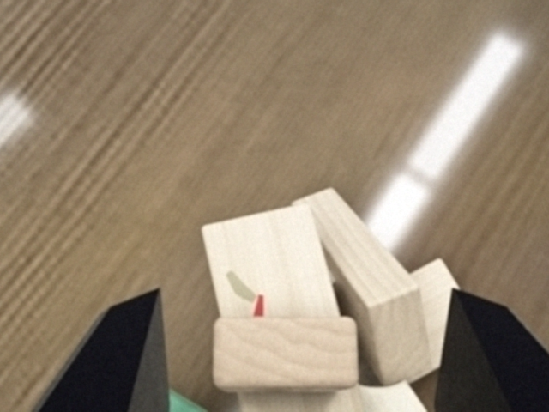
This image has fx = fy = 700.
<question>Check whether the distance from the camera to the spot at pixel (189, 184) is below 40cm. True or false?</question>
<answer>true</answer>
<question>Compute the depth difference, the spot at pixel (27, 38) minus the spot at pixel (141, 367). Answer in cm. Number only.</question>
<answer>15.4</answer>
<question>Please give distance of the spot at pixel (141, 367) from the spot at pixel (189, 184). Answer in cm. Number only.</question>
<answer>14.4</answer>
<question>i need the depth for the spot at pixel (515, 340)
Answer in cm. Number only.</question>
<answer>9.7</answer>
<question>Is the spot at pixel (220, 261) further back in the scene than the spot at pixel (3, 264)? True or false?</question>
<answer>false</answer>
